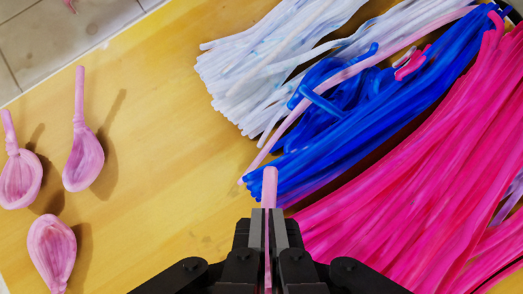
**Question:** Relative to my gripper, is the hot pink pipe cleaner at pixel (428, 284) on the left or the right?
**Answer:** Right, no doubt.

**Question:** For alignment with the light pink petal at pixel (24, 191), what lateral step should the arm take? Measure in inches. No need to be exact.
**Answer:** From here, 10 inches to the left.

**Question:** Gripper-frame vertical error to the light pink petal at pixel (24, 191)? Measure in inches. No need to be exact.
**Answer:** Go 2 inches down.

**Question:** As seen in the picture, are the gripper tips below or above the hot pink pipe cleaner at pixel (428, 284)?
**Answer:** In the picture, the gripper tips are above the hot pink pipe cleaner at pixel (428, 284).

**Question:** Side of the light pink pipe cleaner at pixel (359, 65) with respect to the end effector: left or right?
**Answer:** The answer is right.

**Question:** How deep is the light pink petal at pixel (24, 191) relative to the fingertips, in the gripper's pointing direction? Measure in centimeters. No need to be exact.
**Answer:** 16 centimeters ahead.

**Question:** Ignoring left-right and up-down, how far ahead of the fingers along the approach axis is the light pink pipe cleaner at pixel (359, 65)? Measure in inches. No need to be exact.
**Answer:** Close to 7 inches.

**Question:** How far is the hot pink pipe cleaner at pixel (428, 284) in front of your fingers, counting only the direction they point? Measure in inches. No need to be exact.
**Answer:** About 2 inches, forward only.

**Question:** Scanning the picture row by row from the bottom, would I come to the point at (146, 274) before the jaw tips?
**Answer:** Yes.

